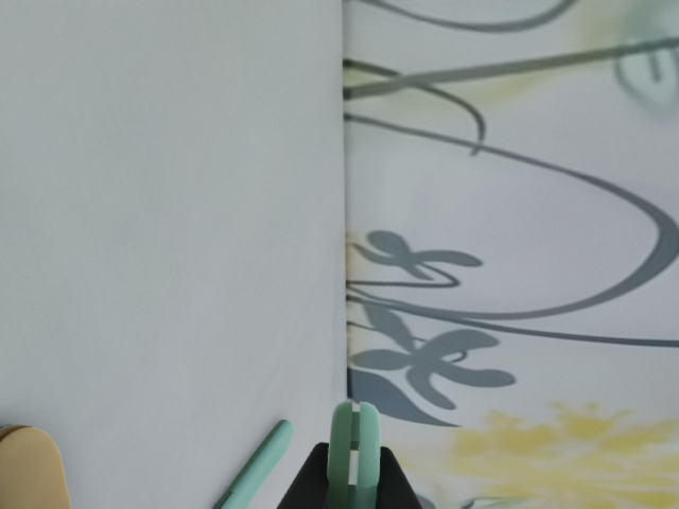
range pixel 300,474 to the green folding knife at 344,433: 0.010 m.
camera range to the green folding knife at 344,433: 0.088 m.
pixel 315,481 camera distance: 0.086 m.
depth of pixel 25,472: 0.128 m.
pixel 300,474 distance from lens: 0.089 m.
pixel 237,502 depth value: 0.274 m.
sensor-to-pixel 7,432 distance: 0.127 m.
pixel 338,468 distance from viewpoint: 0.086 m.
